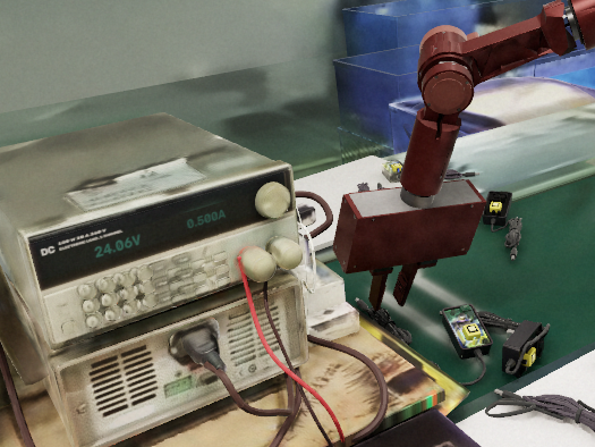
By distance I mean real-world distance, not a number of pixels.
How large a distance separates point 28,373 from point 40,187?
159 mm

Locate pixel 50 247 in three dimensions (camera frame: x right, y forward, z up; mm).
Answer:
(-179, 526, -18)

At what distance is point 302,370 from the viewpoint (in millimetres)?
720

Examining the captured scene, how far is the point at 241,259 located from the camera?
60.4 centimetres

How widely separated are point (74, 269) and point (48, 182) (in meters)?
0.129

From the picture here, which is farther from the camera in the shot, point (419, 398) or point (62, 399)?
point (419, 398)

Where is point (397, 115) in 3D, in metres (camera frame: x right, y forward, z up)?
(0.318, 2.275, 0.345)

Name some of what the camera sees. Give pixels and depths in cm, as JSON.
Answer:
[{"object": "adapter", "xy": [466, 335], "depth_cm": 85.1}]

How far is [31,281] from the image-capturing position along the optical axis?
53.7 cm

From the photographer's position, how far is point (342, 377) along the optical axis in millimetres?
703

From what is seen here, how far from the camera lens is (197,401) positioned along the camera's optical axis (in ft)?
2.125

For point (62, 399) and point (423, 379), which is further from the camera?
point (423, 379)

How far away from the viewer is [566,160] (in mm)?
1464

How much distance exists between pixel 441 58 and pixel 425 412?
34.3 cm

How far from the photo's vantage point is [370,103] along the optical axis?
8.442 ft

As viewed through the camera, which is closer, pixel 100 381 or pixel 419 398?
pixel 100 381

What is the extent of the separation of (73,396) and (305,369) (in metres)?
0.234

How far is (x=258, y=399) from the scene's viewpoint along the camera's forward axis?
0.682m
